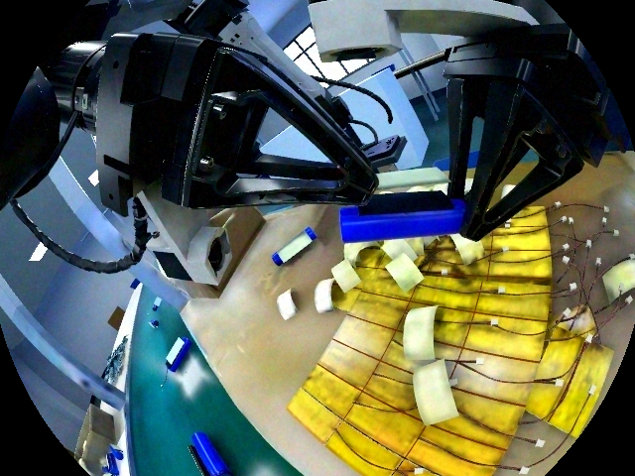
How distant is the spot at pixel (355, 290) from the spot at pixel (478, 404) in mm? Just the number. 138
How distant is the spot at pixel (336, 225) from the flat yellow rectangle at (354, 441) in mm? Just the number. 249
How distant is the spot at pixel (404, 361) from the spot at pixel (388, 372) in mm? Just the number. 12
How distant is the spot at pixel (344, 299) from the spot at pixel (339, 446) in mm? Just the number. 122
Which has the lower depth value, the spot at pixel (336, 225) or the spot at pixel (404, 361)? spot at pixel (404, 361)
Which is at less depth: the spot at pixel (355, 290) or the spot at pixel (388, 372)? spot at pixel (388, 372)
